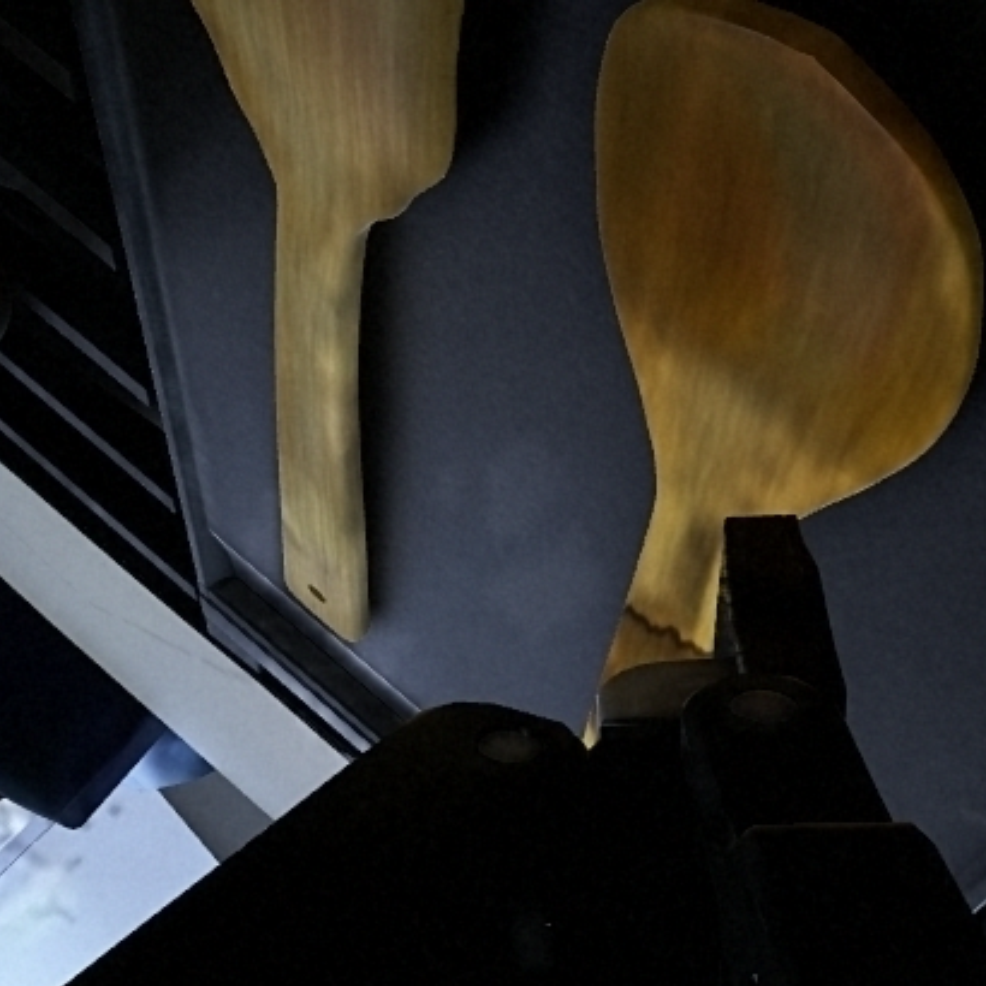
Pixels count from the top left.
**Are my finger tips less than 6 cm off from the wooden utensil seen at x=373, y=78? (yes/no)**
no

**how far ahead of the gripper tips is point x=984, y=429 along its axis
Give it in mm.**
65 mm along the approach axis.

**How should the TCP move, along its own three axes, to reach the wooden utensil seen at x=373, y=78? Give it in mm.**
Shift 60 mm to the left, 35 mm up and 108 mm forward.

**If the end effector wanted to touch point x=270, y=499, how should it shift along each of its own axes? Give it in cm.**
Measured from the fingertips in the tool frame, point x=270, y=499 lies 10.8 cm to the left, 9.5 cm down and 26.6 cm forward.

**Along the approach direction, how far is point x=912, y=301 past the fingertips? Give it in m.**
That'd be 0.054 m.

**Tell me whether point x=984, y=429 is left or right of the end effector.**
From what I can see, right.

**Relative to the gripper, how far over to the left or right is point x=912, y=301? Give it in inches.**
Should be 0.4 in to the right.

